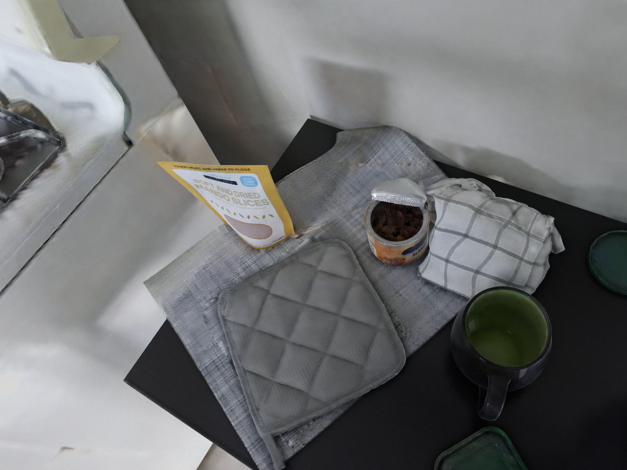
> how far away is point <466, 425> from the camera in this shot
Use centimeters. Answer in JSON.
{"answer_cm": 54.9}
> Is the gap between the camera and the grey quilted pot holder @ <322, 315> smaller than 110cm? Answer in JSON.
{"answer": true}
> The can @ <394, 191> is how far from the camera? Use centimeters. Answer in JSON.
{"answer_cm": 63.0}
